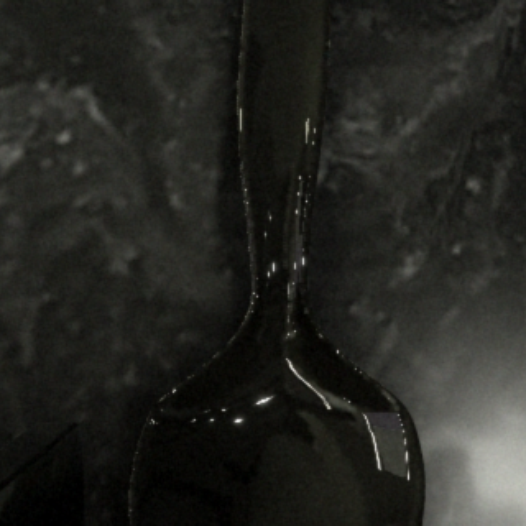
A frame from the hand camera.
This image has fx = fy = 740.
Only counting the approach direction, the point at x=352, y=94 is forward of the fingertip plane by 2.6 in.
